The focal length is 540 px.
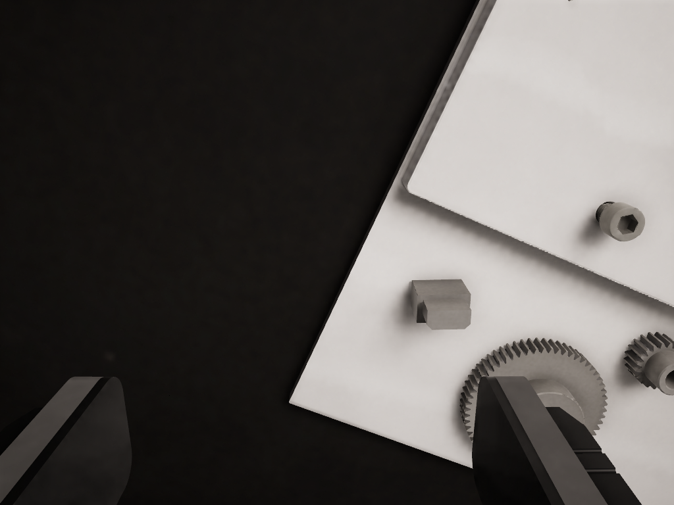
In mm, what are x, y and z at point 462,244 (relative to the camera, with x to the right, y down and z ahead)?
(52, -3, 221)

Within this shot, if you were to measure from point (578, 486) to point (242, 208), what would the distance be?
6.94 inches

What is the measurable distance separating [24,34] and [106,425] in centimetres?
17.4

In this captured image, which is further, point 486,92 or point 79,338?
point 79,338

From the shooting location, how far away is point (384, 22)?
19.9 cm

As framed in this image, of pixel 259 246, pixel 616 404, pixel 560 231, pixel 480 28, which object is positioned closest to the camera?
pixel 480 28

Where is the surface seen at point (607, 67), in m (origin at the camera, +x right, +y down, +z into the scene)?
(0.094, -0.064, 0.186)

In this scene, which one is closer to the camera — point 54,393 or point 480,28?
point 480,28

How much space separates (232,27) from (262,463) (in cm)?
19.8

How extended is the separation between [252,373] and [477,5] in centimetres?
17.8

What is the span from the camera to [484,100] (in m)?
0.189

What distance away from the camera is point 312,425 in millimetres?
256

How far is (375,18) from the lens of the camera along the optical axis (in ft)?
0.650

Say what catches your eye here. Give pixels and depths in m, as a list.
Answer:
- socket head screw [621,217]: 0.193 m
- small grey gear [645,354]: 0.229 m

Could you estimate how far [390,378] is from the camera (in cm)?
24.1

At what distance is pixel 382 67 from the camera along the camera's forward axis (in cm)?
20.4

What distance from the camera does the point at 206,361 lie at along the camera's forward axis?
24.4 centimetres

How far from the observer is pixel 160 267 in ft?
0.750
